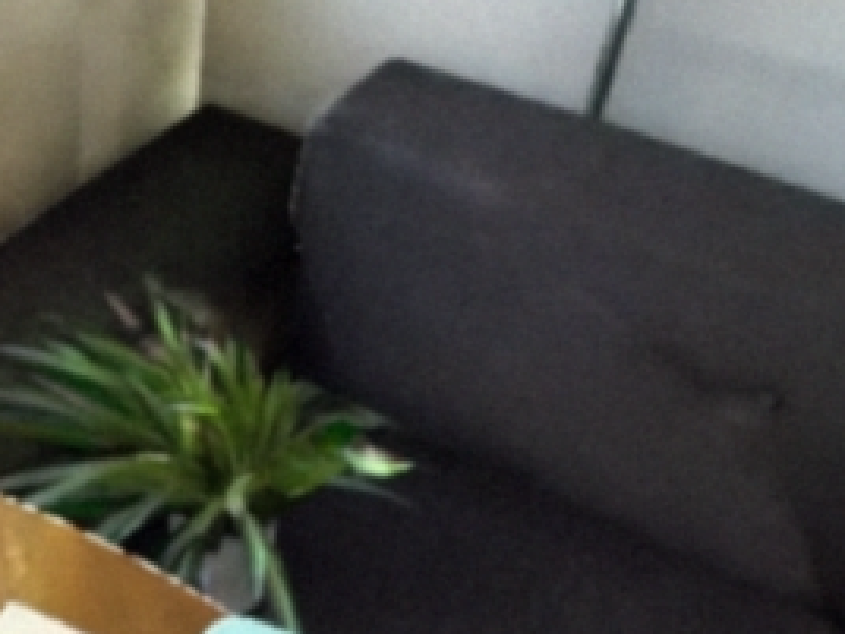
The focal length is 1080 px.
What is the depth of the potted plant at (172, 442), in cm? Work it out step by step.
Real size ≈ 21.9 cm
Endpoints: (128, 532), (233, 324)
Size in the image = √((233 − 128)² + (532 − 324)²) = 233 px
Depth = focal length × real size / size in the image = 1080 × 21.9 / 233 = 101.5 cm
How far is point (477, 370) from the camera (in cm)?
127.6
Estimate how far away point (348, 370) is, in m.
1.371
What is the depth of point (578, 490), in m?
1.286
